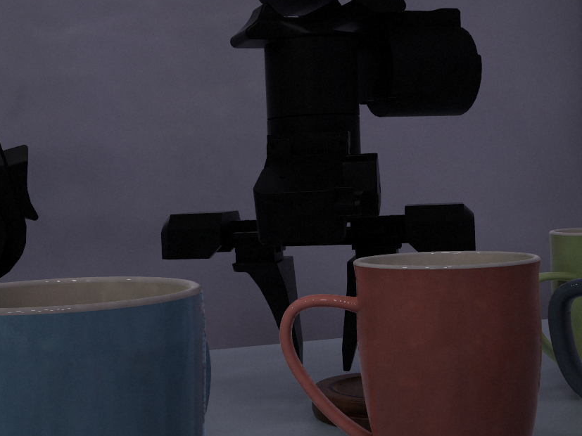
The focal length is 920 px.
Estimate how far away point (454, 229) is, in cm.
51.9
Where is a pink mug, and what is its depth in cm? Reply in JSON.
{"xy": [458, 336], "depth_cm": 38.0}
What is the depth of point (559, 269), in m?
0.578
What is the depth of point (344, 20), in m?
0.570
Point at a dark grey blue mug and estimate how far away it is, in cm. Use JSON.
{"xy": [566, 347], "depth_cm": 33.7}
